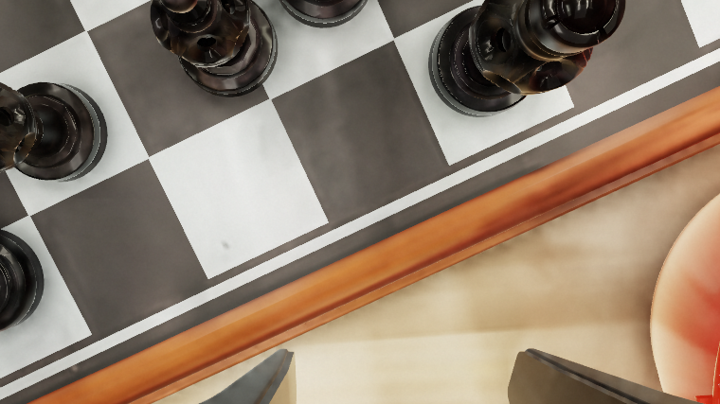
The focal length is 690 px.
how far from the black rook @ (508, 41) are the gripper tips right now
Roughly is fine.
=> 8 centimetres
Which way is the spot at (60, 222) from the gripper, left or right?
=> Left
Where does the black pawn @ (232, 55) sit laterally compared with the fingertips? Roughly is fine.
=> Left 3 centimetres
How far is the black pawn @ (232, 55) beyond where the jaws currently end, along the gripper axis? Roughly is fine.
=> 7 centimetres
Distance between end-effector fingertips and the spot at (372, 21)? Roughly is fine.
=> 12 centimetres
How far in front of the end effector tip, along its axis, is the spot at (60, 222)? Roughly is fine.
=> 8 centimetres
